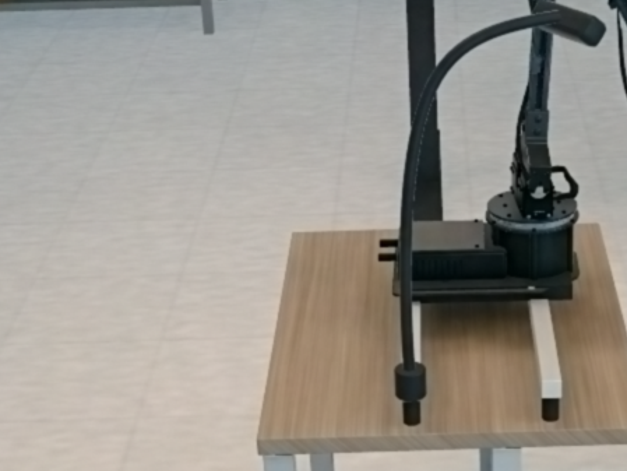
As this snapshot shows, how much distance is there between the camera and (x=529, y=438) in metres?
1.655

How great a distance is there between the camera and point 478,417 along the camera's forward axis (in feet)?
5.523

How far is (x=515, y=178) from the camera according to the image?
1.843 m

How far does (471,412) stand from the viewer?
5.553ft

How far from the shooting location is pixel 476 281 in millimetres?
1833

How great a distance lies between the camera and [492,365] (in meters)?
1.786

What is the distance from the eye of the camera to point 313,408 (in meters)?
1.722

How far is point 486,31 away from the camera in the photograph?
154.8cm

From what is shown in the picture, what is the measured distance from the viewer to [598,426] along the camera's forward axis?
164.9 cm
